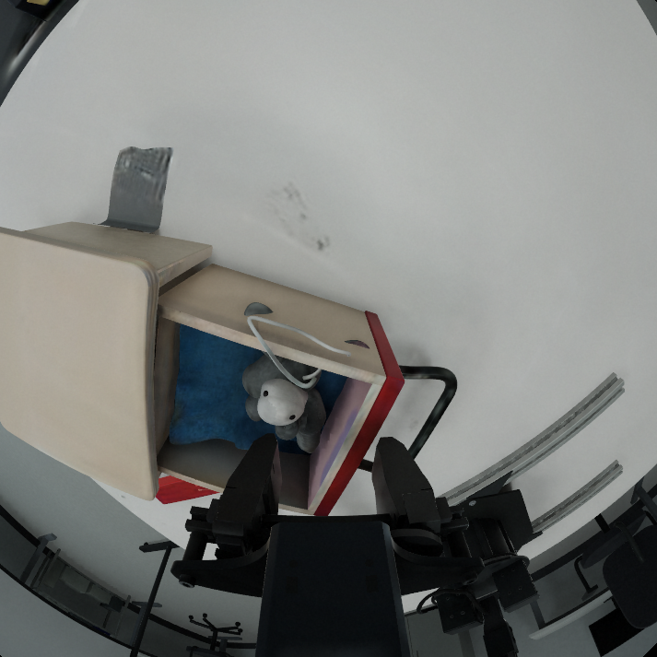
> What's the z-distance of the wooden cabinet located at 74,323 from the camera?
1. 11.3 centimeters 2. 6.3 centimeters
1.
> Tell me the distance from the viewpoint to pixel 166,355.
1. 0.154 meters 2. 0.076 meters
1.
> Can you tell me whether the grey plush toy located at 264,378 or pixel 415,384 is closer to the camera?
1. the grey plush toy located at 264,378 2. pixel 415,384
1.
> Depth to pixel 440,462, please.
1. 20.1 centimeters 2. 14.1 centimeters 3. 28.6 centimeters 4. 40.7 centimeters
3.
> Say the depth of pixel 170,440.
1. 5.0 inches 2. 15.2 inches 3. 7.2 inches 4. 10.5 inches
3.
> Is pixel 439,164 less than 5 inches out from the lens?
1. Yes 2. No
2.
